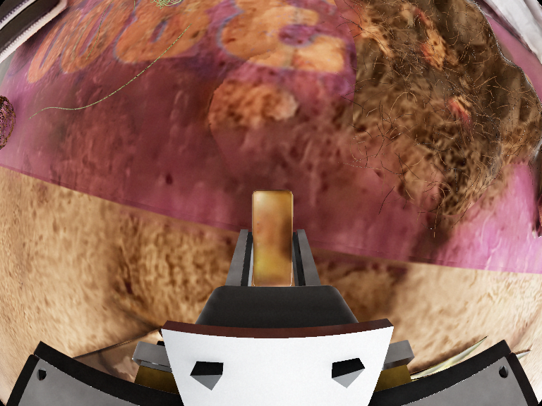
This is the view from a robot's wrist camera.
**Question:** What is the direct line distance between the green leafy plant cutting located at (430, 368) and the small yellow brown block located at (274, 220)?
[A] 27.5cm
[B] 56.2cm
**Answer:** [A]

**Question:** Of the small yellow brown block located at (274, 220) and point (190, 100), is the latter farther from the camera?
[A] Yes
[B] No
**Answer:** [A]

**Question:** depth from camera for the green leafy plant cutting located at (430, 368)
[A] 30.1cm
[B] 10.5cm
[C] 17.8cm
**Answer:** [C]

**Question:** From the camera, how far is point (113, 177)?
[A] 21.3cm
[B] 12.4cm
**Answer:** [A]

